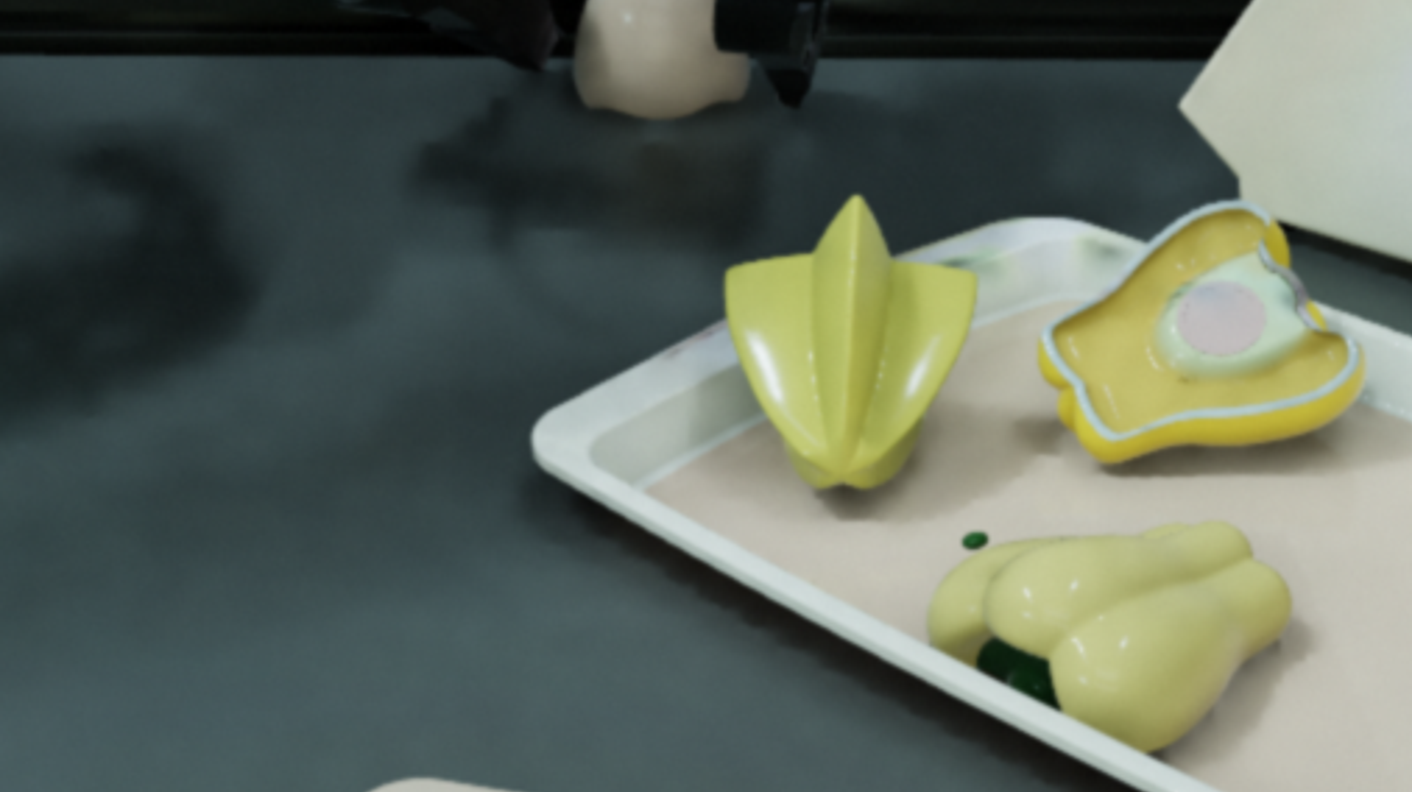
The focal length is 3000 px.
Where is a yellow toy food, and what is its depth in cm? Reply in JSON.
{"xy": [805, 352], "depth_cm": 55.6}
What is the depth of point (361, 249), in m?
0.670
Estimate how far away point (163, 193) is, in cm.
70.1
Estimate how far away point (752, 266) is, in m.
0.572
